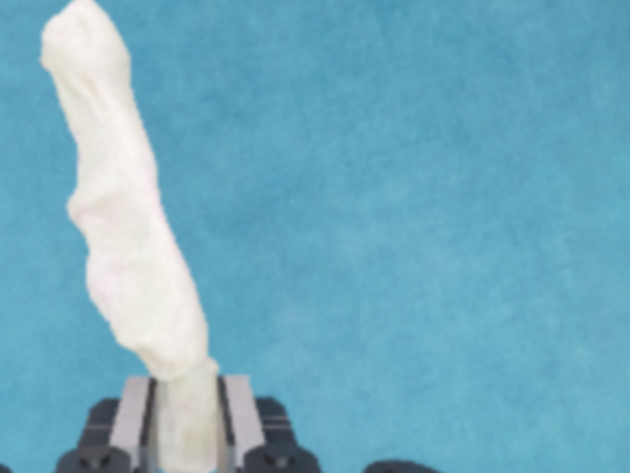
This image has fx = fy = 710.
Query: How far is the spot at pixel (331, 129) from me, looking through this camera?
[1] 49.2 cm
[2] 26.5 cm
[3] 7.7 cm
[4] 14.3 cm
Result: [2]
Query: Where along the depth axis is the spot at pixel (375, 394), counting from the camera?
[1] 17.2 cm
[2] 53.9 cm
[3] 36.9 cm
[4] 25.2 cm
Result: [4]
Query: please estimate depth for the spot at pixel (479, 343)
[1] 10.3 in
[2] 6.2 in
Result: [1]
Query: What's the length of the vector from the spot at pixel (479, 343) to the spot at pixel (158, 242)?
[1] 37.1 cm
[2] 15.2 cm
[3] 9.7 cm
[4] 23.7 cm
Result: [2]
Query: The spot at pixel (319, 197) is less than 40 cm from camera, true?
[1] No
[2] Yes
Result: [2]
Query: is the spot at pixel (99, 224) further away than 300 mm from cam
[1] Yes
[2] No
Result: [2]
